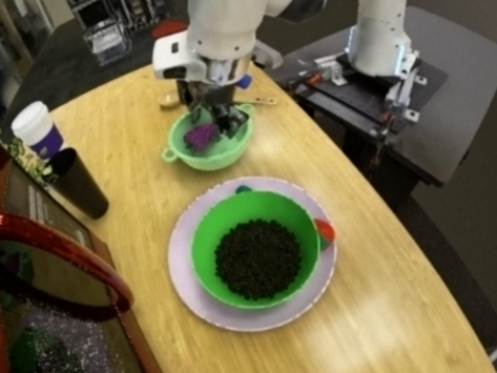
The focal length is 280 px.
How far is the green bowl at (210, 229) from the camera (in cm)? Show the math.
Real span: about 16.0 cm
Edge pixels: (191, 249), (319, 249)
Apparent span = 319 - 191 = 128 px
Depth = focal length * real span / apparent span = 280 * 16.0 / 128 = 35.0 cm
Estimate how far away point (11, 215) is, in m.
0.15
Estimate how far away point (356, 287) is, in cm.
34.9
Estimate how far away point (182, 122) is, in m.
0.53
